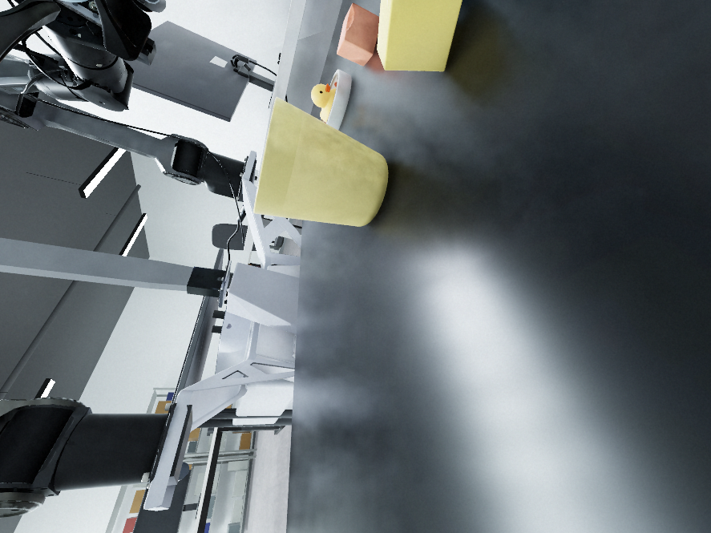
What's the camera depth reading for the surface at (485, 272)? Give it in centimeters. Answer in a sentence. Answer: The z-distance from the camera to the surface at (485, 272) is 10.2 cm.
nearer the camera? the orange block @ (365, 30) or the yellow cup @ (302, 173)
Answer in a sentence. Answer: Of the orange block @ (365, 30) and the yellow cup @ (302, 173), the shallower in depth is the yellow cup.
How far away from the viewer does the surface at (181, 69) sit? Give it in centimeters. Answer in a sentence. Answer: From where the picture was taken, the surface at (181, 69) is about 84.9 cm away.
What's the distance to the surface at (89, 103) from the camera position? Give it in centimeters. Answer in a sentence. Answer: Measured from the camera, the surface at (89, 103) is 129.9 cm away.
What is the depth value of the surface at (374, 201)? Give it in centimeters. Answer in a sentence. Answer: Seen from the camera, the surface at (374, 201) lies at a depth of 19.4 cm.
Work out how far the surface at (490, 443) is from the camera's viewpoint. Give it in centimeters. Answer in a sentence. Answer: The estimated depth of the surface at (490, 443) from the camera is 8.7 cm.
Judge whether the surface at (324, 255) lies more than 80 cm away from the camera. Return a boolean. Answer: False
